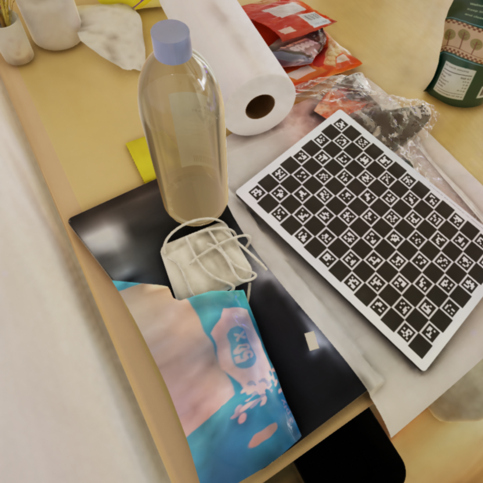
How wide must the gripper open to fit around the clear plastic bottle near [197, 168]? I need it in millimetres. Approx. 75 mm
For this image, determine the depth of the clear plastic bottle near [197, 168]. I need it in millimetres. Approx. 445 mm
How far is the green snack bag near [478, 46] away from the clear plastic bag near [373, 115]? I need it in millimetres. Approx. 185 mm
